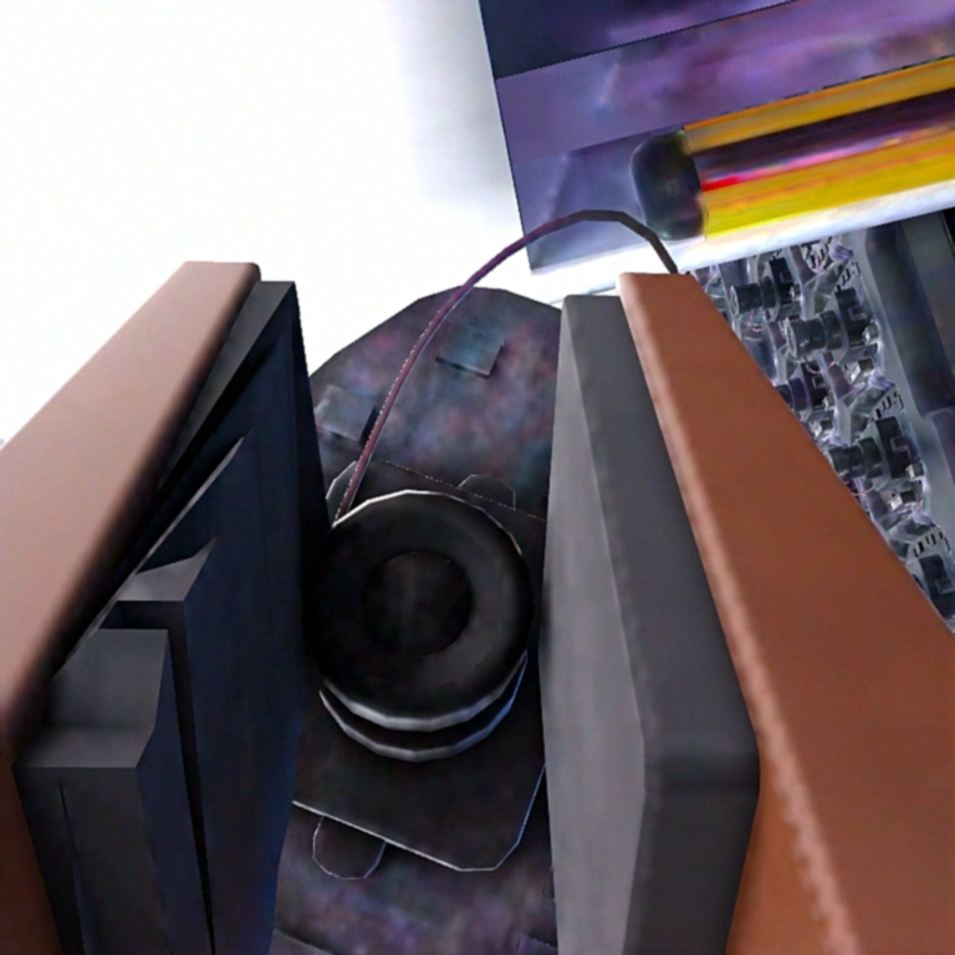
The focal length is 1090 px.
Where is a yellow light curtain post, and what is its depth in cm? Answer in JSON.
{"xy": [759, 152], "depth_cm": 30.2}
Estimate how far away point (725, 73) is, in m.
0.343
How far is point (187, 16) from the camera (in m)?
0.187
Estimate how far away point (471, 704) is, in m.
0.062
